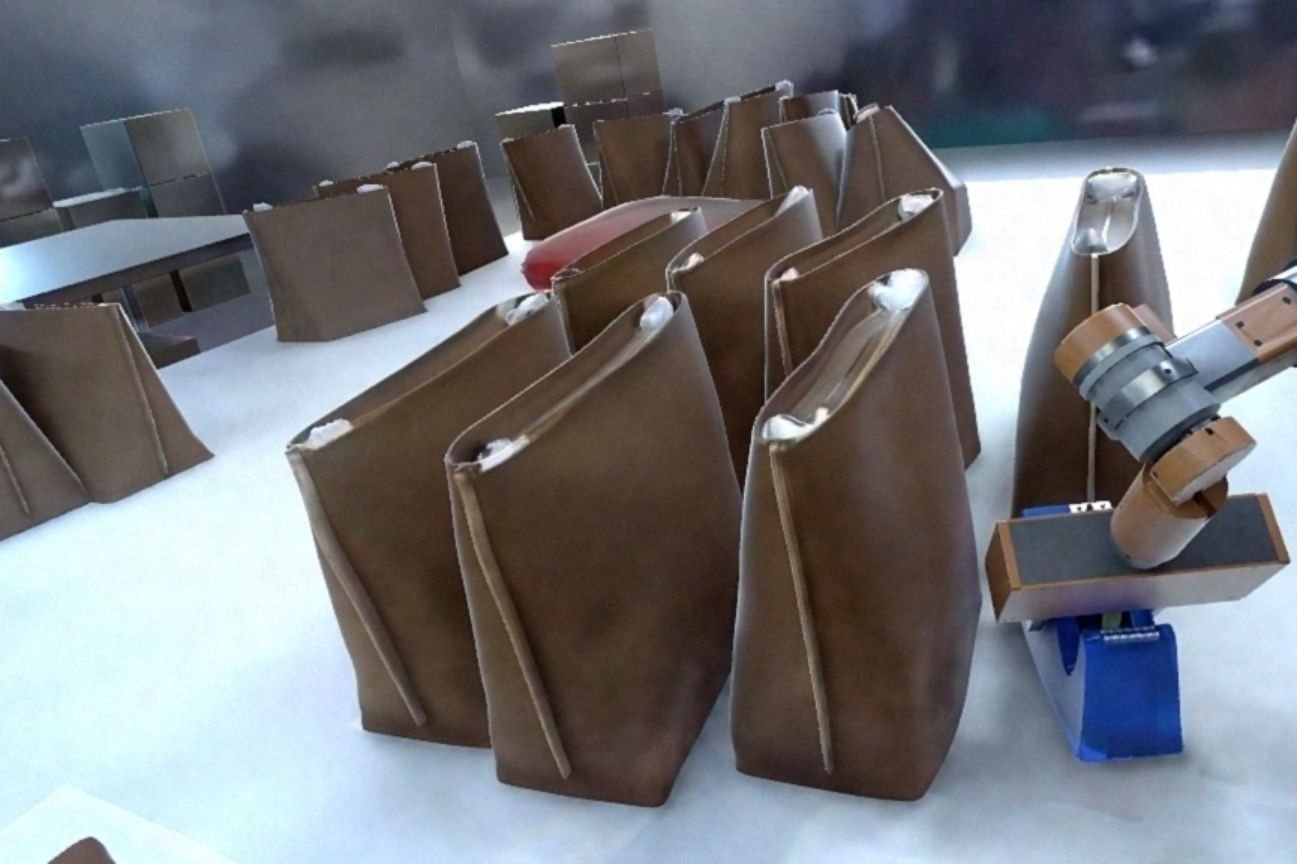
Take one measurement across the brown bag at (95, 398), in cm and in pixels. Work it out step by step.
Actual size ≈ 29.7 cm
Edges: (36, 304), (150, 485)
Size in pixels = √((150 − 36)² + (485 − 304)²) = 214 px
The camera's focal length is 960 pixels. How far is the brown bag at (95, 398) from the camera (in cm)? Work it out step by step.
Distance from the camera = focal length × actual size / size in pixels = 960 × 29.7 / 214 = 133.2 cm
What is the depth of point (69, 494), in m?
1.376
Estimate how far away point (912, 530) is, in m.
0.633
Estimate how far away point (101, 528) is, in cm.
130.6
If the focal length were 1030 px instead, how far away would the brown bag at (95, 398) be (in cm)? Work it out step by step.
Distance from the camera = focal length × actual size / size in pixels = 1030 × 29.7 / 214 = 142.9 cm
